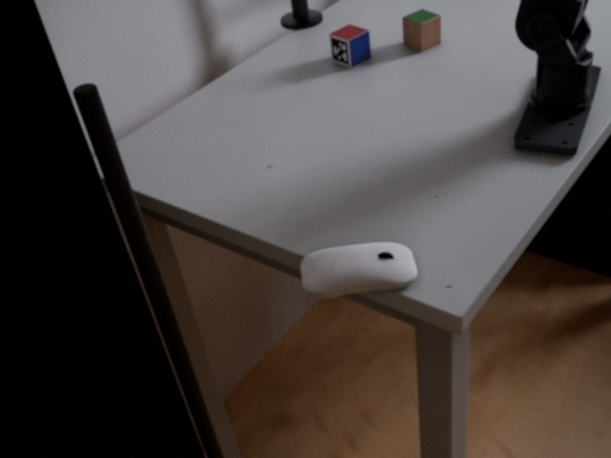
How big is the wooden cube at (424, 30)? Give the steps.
Real size: about 5.4 cm
Endpoints: (402, 30), (441, 30)
Size in pixels = 441 - 402 = 39 px
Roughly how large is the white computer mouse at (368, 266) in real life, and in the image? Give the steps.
Real size: about 10.5 cm
Endpoints: (301, 277), (414, 260)
Size in pixels = sqrt((414 - 301)^2 + (277 - 260)^2) = 114 px
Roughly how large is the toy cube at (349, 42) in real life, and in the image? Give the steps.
Real size: about 6.4 cm
Endpoints: (348, 24), (352, 67)
Size in pixels = sqrt((352 - 348)^2 + (67 - 24)^2) = 43 px
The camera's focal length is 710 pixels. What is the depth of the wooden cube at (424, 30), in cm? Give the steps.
Distance from the camera = focal length * real size / size in pixels = 710 * 5.4 / 39 = 98.3 cm
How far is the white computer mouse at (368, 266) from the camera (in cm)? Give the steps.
Distance from the camera = focal length * real size / size in pixels = 710 * 10.5 / 114 = 65.4 cm
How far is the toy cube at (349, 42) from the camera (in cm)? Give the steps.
Distance from the camera = focal length * real size / size in pixels = 710 * 6.4 / 43 = 105.7 cm
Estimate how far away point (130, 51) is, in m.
1.03
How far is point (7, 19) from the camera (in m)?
0.58
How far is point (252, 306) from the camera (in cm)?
148.5
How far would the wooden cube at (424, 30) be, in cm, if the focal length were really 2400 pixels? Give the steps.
Distance from the camera = focal length * real size / size in pixels = 2400 * 5.4 / 39 = 332.3 cm
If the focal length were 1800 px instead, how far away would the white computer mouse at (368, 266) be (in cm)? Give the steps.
Distance from the camera = focal length * real size / size in pixels = 1800 * 10.5 / 114 = 165.8 cm
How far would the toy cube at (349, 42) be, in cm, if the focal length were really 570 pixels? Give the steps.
Distance from the camera = focal length * real size / size in pixels = 570 * 6.4 / 43 = 84.8 cm
